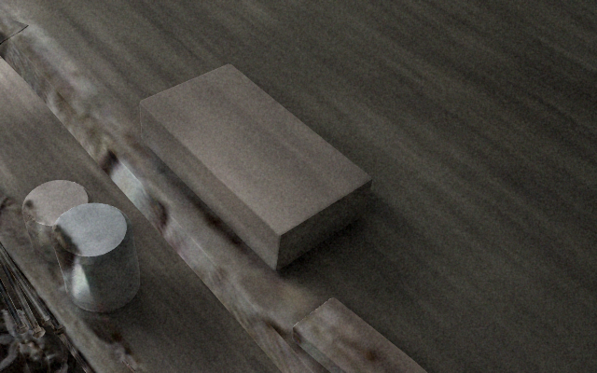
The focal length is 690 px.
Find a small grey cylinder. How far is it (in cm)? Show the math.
Position in the image: (79, 247)
Edges: (83, 204), (113, 310)
Size in pixels = sqrt((113 - 83)^2 + (310 - 204)^2) = 110 px
Real size ≈ 12.3 cm
Distance = focal length * real size / size in pixels = 690 * 12.3 / 110 = 77.2 cm
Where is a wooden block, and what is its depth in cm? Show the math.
Position in the image: (186, 130)
Edges: (206, 204), (293, 115)
Size in pixels = sqrt((293 - 206)^2 + (204 - 115)^2) = 124 px
Real size ≈ 7.4 cm
Distance = focal length * real size / size in pixels = 690 * 7.4 / 124 = 41.2 cm
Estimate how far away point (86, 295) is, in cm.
74.2
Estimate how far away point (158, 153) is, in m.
0.417
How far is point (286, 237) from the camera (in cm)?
35.2
